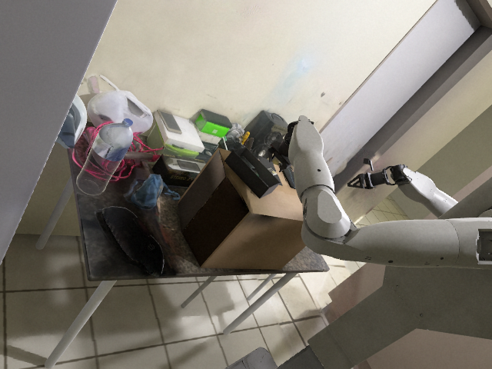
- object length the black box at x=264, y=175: 0.19 m.
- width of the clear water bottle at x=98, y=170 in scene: 0.10 m.
